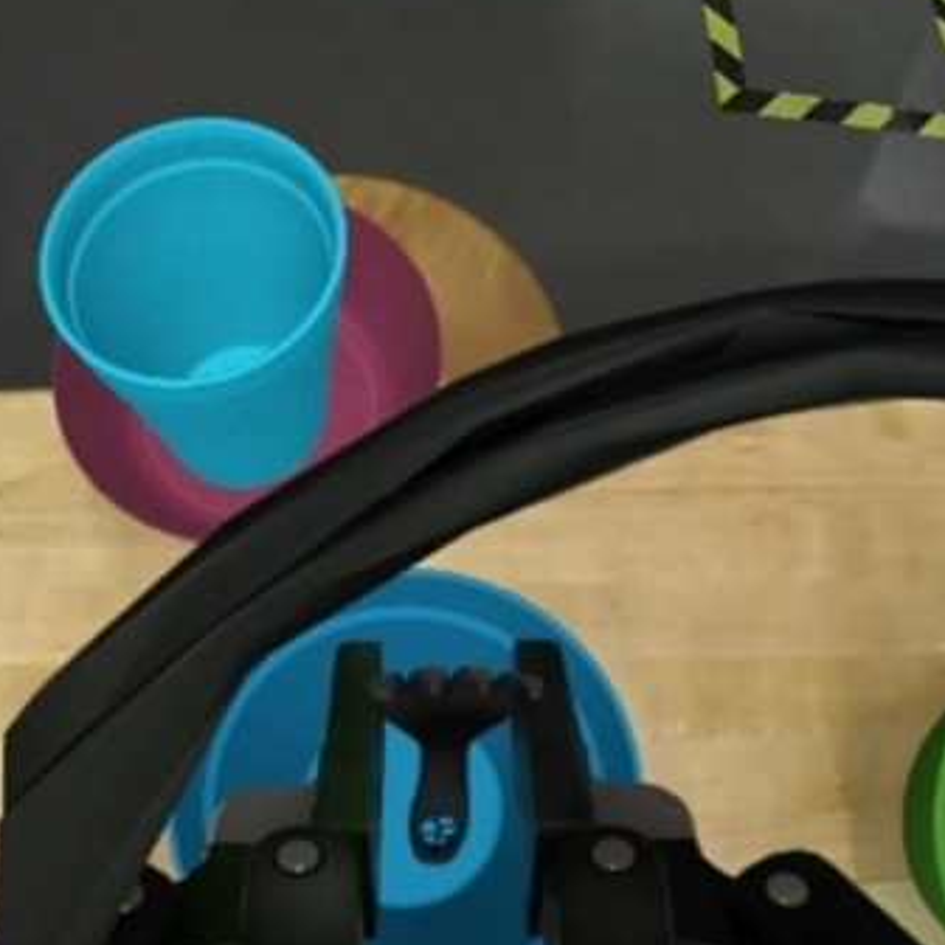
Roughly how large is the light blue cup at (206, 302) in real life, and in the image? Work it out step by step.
Real span ~ 7.3 cm
Edge pixels: (115, 392), (331, 182)
Span in pixels = sqrt((331 - 115)**2 + (392 - 182)**2) = 301 px
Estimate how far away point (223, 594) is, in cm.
6.8
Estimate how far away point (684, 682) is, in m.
0.359
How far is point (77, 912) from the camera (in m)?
0.070
